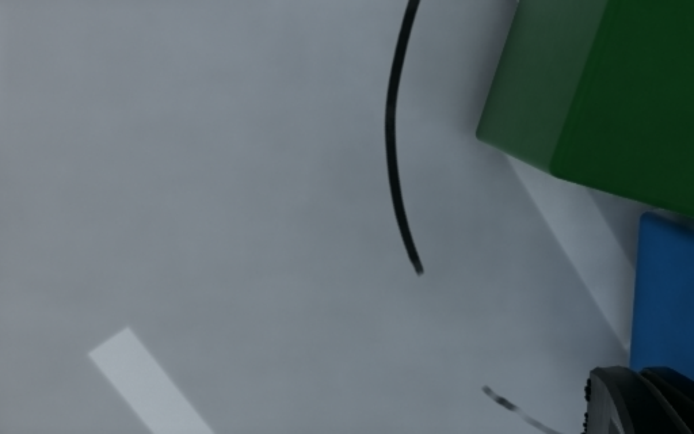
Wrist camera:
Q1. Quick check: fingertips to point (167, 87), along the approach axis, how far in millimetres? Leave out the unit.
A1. 37

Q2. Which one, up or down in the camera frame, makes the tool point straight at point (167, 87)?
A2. up

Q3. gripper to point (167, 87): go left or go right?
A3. left

